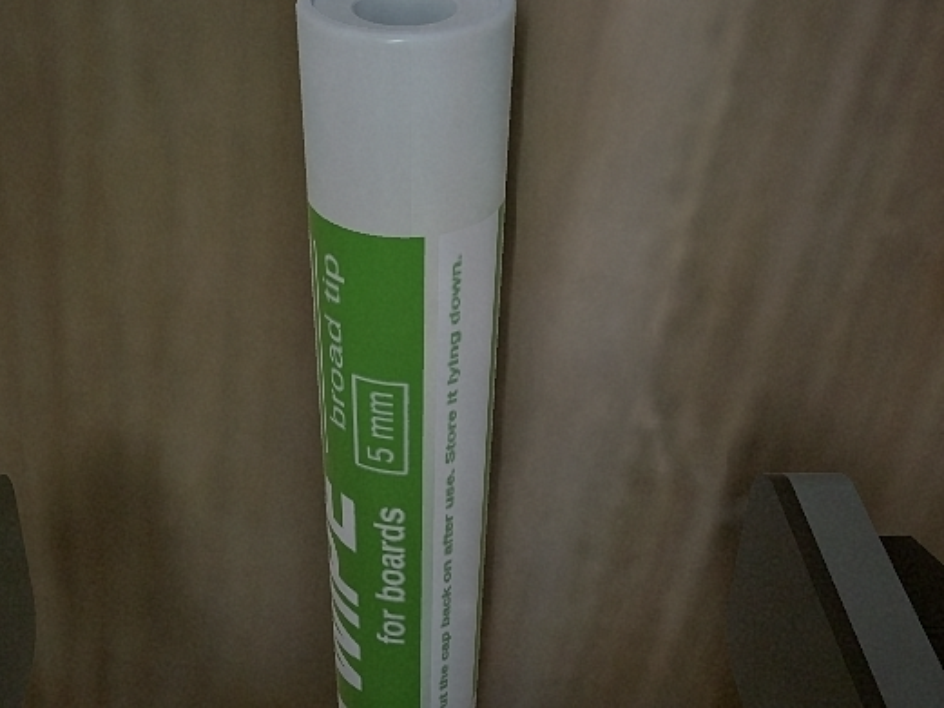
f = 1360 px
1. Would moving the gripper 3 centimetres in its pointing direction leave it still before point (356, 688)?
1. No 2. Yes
1
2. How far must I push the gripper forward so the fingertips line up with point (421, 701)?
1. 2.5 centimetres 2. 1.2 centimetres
2
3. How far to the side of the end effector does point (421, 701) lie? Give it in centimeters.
Right: 0.5 centimetres.
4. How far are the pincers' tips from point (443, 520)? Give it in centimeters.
1.5 centimetres.
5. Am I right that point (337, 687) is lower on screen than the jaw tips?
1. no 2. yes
2
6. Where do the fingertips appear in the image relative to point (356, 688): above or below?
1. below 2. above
2
